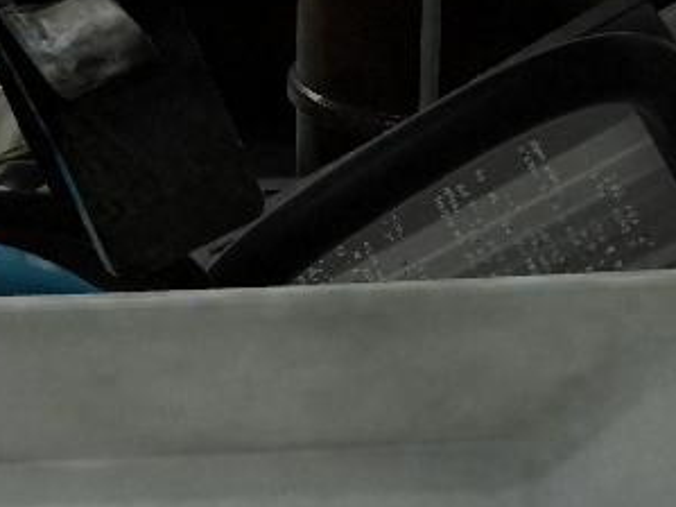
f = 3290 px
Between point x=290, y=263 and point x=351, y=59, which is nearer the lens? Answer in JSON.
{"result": "point x=290, y=263"}
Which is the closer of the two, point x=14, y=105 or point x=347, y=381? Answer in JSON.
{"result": "point x=14, y=105"}
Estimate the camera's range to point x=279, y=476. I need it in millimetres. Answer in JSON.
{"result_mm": 540}
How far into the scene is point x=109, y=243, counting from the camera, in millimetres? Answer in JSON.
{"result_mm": 405}
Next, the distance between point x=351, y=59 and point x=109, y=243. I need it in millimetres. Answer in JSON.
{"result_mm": 618}
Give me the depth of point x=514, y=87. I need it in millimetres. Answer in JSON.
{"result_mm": 658}
